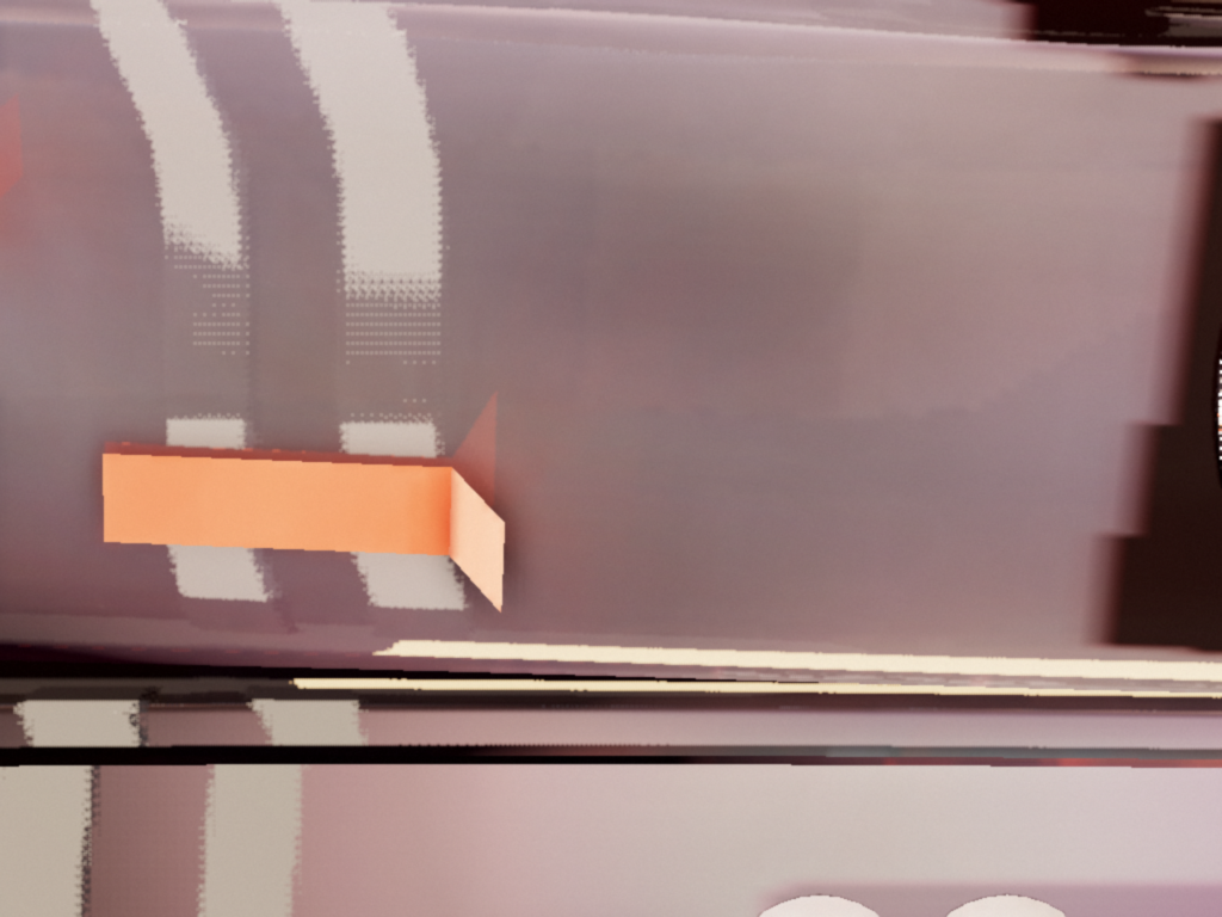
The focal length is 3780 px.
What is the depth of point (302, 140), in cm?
59.6
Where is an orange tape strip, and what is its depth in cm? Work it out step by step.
Pixel: (167, 487)
Edges: (102, 473), (503, 544)
Size in the image = √((503 - 102)² + (544 - 473)²) = 407 px
Physical size ≈ 6.8 cm
Depth = focal length · physical size / size in the image = 3780 · 6.8 / 407 = 63.2 cm
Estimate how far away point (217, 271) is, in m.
0.606
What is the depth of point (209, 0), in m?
0.586
